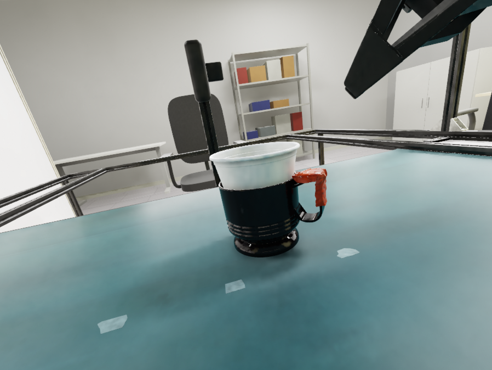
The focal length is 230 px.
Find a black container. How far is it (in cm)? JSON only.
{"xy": [255, 235], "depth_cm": 19.8}
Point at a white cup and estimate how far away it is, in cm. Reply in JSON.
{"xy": [276, 163], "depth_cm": 17.8}
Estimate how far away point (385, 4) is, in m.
0.114
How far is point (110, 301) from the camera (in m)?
0.183
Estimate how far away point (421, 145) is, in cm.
47.4
